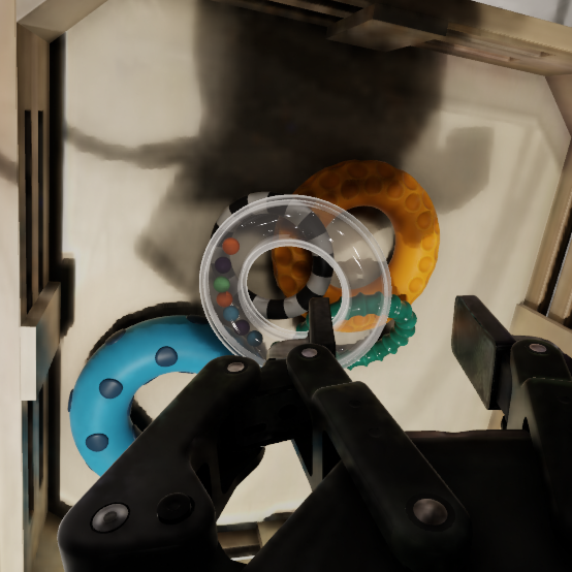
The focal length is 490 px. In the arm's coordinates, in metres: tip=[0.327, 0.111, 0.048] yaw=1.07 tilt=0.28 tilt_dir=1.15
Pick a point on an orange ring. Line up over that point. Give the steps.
Orange ring: at (404, 200)
Where the gripper would land: (363, 294)
Error right in the image ≈ 0.037 m
Error up in the image ≈ 0.028 m
Image right, in the arm's axes = (cos(yaw), sin(yaw)) = (cos(1.07), sin(1.07)) = (0.480, 0.877)
Image up, in the arm's axes = (-sin(yaw), cos(yaw)) = (-0.877, 0.480)
Move = error right × image right + error up × image up = 0.037 × (0.480, 0.877) + 0.028 × (-0.877, 0.480) = (-0.007, 0.046) m
Target = tip + move = (0.327, 0.111) + (-0.007, 0.046) = (0.320, 0.157) m
Length of the move = √((-0.007)² + 0.046²) = 0.047 m
Lined up before the move (within 0.02 m)? 0.047 ≥ 0.02, so no
